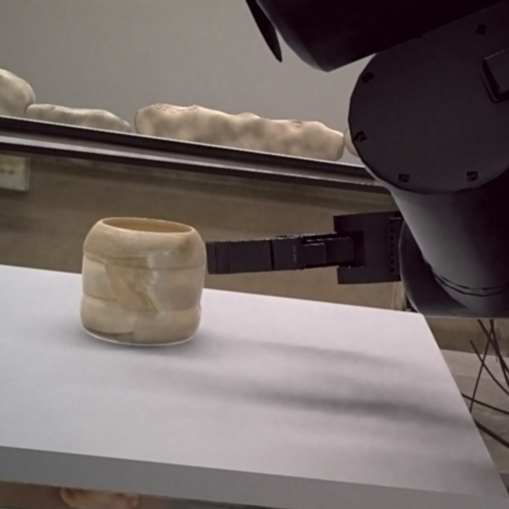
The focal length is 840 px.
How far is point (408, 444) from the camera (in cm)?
57.0
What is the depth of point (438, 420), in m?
0.625
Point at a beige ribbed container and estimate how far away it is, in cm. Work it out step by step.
Pixel: (142, 296)
Opposite edges: (81, 277), (203, 286)
Apparent span = √((203 − 81)² + (286 − 277)²) = 122 px
True span ≈ 10.4 cm
Depth = focal length × true span / apparent span = 840 × 10.4 / 122 = 71.6 cm
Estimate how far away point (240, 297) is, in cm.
95.2
